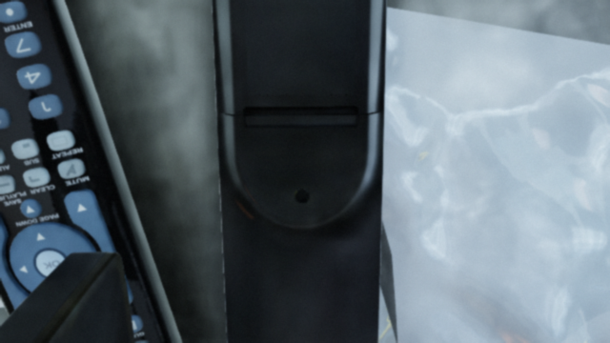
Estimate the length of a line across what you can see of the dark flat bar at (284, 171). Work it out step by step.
True size ~ 4.8 cm
Edges: (219, 171), (382, 171)
Apparent size = 382 - 219 = 163 px
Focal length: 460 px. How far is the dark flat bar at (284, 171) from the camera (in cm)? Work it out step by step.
Depth = focal length * true size / apparent size = 460 * 4.8 / 163 = 13.5 cm
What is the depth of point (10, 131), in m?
0.128
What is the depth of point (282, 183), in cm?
12.8
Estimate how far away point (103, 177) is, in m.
0.134
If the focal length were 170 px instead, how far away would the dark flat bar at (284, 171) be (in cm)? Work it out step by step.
Depth = focal length * true size / apparent size = 170 * 4.8 / 163 = 5.0 cm
